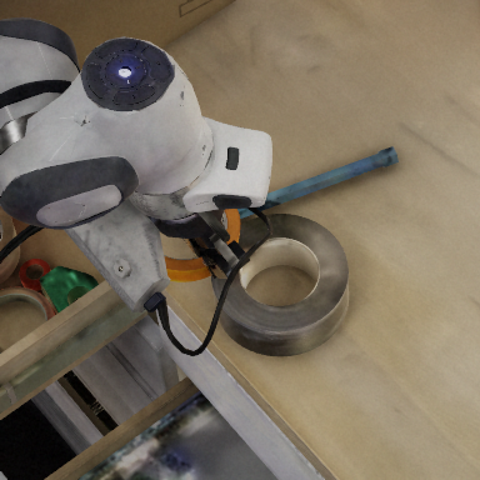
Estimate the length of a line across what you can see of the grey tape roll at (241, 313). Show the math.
Physical size ≈ 13.6 cm
Edges: (260, 353), (325, 228)
Size in the image = sqrt((325 - 260)^2 + (353 - 228)^2) = 141 px
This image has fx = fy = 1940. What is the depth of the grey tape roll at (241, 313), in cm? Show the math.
Distance from the camera = focal length * physical size / size in the image = 1940 * 13.6 / 141 = 187.1 cm
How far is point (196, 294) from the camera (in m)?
1.908
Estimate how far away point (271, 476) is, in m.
2.061
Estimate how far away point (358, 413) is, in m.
1.837
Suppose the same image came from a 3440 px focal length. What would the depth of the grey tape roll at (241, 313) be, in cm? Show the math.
Distance from the camera = focal length * physical size / size in the image = 3440 * 13.6 / 141 = 331.8 cm
